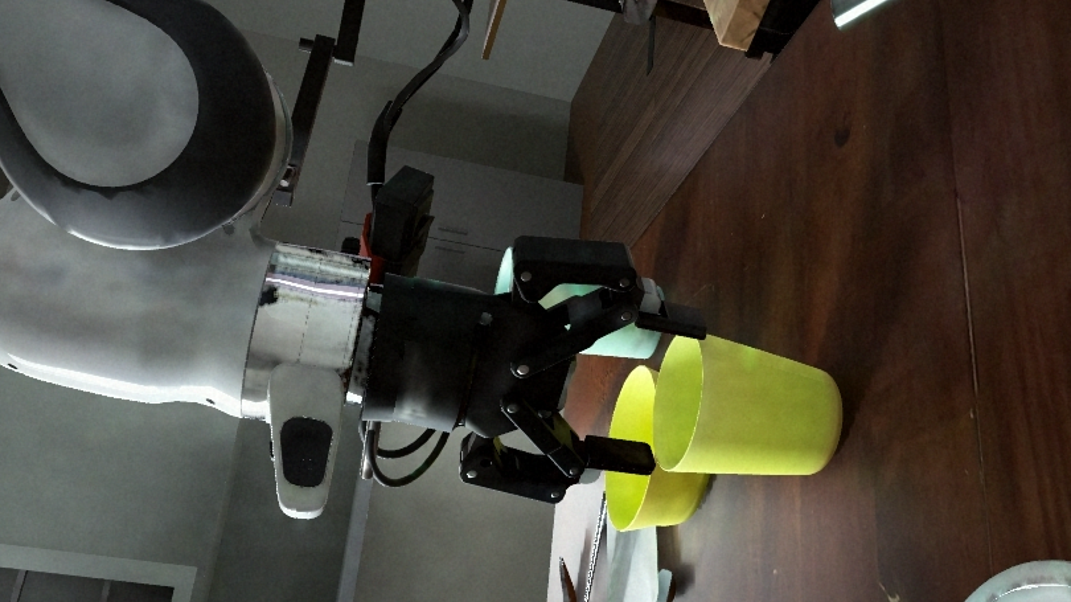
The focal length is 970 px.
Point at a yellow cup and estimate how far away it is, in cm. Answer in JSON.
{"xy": [706, 428], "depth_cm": 48.4}
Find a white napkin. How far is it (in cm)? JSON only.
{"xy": [626, 551], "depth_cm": 82.5}
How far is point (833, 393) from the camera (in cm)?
51.2
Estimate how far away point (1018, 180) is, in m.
0.407
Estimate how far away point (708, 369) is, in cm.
48.9
